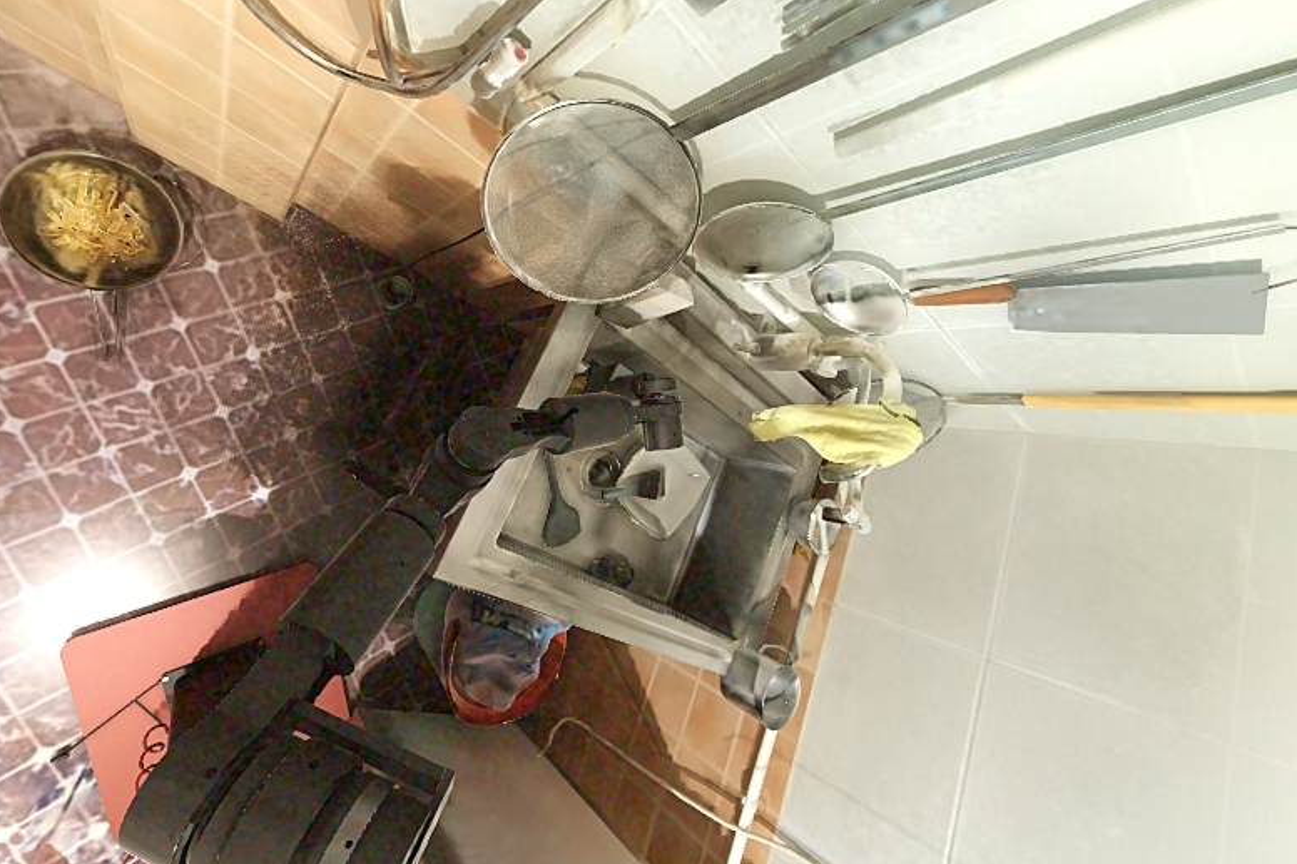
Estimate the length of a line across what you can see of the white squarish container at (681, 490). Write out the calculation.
Real size: about 21.2 cm
Edge pixels: (630, 517), (693, 453)
Size in pixels = sqrt((693 - 630)^2 + (517 - 453)^2) = 90 px
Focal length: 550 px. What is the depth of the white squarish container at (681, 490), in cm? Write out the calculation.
Distance = focal length * real size / size in pixels = 550 * 21.2 / 90 = 129.6 cm
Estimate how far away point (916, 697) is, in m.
1.062
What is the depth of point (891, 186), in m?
0.625
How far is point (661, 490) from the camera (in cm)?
130.8
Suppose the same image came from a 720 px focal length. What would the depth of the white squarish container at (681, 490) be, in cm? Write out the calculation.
Distance = focal length * real size / size in pixels = 720 * 21.2 / 90 = 169.6 cm
